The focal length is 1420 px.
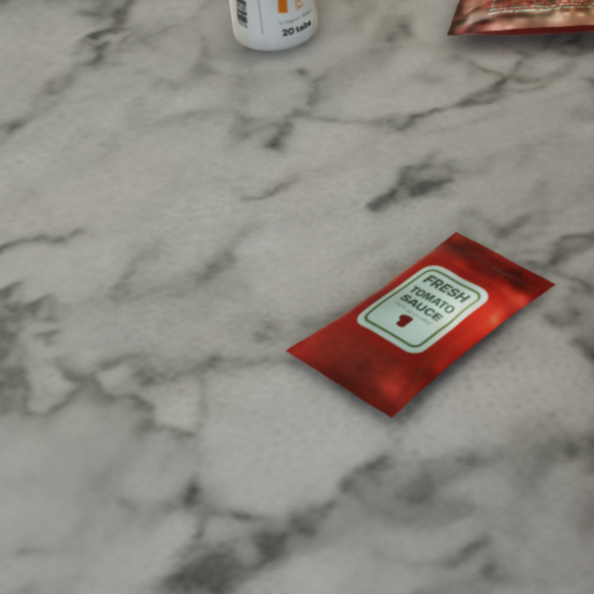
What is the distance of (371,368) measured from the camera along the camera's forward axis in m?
0.345

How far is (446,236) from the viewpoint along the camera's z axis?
1.272 ft

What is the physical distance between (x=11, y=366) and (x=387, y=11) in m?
0.193

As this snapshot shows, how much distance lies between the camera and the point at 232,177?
417mm

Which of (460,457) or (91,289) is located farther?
(91,289)

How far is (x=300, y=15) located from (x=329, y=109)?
4.1 cm

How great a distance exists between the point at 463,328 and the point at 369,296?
27 millimetres

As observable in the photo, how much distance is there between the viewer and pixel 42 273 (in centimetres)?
39.1

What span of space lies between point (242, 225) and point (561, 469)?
123mm

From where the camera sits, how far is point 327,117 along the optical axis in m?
0.436

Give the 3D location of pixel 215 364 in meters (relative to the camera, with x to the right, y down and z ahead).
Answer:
(-0.021, 0.017, 0.358)

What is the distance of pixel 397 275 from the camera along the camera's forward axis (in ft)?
1.227

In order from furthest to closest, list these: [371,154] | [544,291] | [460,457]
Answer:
[371,154]
[544,291]
[460,457]

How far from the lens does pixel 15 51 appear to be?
48.2 centimetres

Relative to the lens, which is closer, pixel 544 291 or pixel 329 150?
pixel 544 291

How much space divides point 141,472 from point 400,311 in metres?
0.077

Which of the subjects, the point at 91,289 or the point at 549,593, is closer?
the point at 549,593

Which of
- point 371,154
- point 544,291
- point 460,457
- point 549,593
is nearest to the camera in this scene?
point 549,593

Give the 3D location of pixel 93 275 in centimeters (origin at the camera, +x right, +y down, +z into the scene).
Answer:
(-5.6, -0.6, 38.9)

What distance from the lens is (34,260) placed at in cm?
39.6

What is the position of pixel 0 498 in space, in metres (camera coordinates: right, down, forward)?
(-0.069, 0.047, 0.330)

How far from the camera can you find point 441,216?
394 mm

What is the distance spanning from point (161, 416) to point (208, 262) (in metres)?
0.058
